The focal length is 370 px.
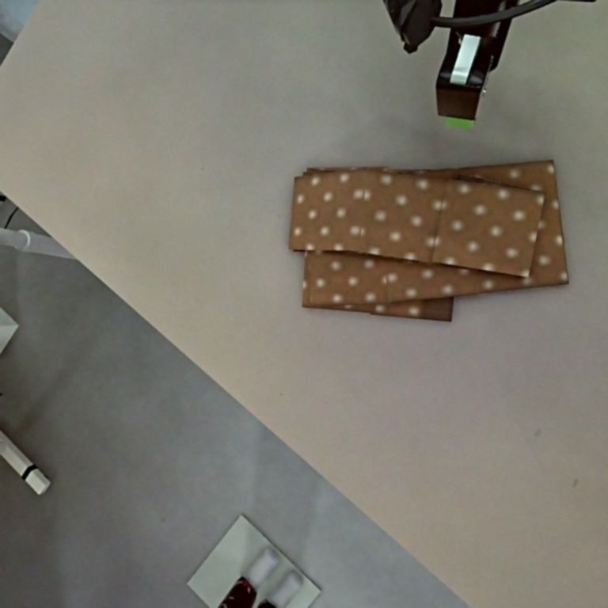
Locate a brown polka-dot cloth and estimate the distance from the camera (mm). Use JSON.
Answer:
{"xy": [413, 241], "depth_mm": 366}

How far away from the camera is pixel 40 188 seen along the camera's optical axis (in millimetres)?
507

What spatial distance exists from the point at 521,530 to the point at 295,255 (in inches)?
14.57

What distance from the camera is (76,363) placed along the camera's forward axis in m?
1.534

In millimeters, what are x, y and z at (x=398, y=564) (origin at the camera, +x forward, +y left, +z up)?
(1243, -320, -882)

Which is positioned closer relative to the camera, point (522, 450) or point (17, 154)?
point (522, 450)

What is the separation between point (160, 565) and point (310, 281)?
156.3 cm

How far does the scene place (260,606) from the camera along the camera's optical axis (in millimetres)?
1242

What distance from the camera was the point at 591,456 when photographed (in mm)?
359

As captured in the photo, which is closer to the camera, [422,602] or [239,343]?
[239,343]

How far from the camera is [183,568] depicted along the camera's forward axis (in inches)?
55.47

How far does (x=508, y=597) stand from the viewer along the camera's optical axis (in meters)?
0.372

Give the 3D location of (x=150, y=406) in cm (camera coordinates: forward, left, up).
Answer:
(145.6, 61.0, -40.6)

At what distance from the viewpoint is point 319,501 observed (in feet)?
4.281

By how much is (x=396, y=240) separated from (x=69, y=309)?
1.604 meters

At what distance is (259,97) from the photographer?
1.450 ft

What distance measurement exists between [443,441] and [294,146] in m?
0.369

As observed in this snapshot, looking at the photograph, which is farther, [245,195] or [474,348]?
[245,195]
